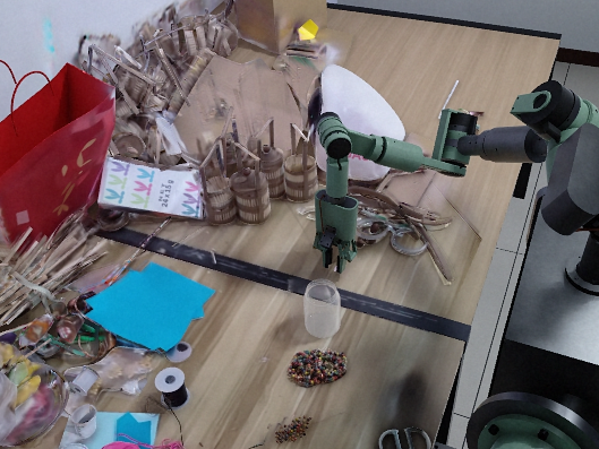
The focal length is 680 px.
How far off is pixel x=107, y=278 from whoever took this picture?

About 1.65 metres

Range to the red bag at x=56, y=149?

About 1.54 metres

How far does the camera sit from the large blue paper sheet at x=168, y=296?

About 1.58 metres

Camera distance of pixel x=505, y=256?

About 2.67 metres

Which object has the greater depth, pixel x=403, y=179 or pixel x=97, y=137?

Pixel x=403, y=179

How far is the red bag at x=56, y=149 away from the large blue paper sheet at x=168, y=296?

About 0.42 metres

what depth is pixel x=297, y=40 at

About 2.45 metres

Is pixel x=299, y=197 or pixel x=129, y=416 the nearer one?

Pixel x=129, y=416

